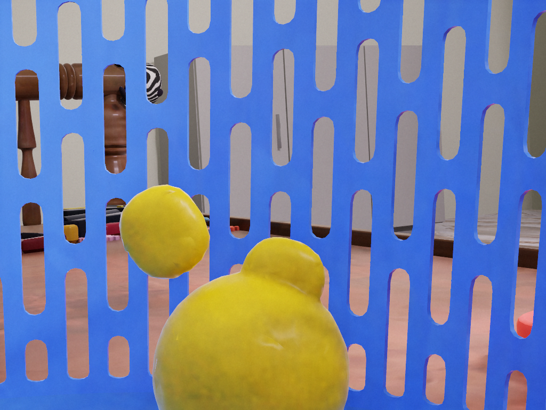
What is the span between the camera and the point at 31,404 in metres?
0.362

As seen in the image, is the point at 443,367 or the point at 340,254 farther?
the point at 443,367

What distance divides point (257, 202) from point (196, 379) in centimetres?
11.7

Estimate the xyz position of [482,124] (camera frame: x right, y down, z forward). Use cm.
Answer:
(6.7, -2.6, 29.8)

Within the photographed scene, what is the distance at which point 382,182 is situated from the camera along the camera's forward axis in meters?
0.324

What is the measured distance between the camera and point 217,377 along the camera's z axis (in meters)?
0.242

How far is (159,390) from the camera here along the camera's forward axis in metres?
0.257

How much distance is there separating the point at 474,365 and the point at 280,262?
0.750 feet

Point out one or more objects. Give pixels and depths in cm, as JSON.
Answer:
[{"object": "blue basket", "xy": [300, 30], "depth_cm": 34.9}]

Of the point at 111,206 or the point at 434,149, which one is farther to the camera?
the point at 111,206

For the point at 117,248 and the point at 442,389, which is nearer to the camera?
the point at 442,389

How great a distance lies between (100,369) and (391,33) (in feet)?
0.552

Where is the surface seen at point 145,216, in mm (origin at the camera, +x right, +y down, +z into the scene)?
(-37, 3, 268)

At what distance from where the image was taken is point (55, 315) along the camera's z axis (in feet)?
1.200

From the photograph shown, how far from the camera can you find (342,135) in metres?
0.336

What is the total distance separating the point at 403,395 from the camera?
1.021 feet

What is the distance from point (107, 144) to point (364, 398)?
4.310ft

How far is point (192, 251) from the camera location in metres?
0.268
